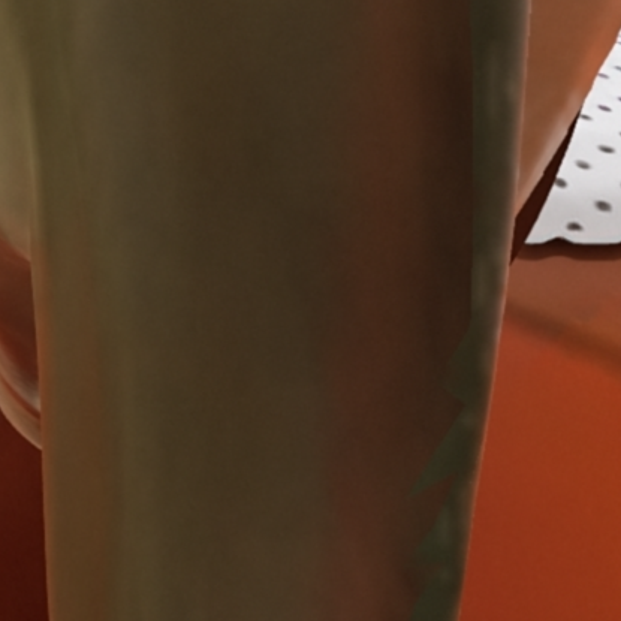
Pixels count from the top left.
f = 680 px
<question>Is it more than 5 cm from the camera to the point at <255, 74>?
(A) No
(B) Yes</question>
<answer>(A) No</answer>
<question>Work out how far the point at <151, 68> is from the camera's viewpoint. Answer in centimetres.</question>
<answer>2.2 cm.</answer>
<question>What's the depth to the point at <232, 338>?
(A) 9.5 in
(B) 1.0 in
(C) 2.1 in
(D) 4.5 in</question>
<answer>(B) 1.0 in</answer>
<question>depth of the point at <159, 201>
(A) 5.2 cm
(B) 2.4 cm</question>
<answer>(B) 2.4 cm</answer>
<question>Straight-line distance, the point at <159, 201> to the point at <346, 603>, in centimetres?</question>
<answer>1.7 cm.</answer>
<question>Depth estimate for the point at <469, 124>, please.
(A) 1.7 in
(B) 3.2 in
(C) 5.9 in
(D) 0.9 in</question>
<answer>(D) 0.9 in</answer>
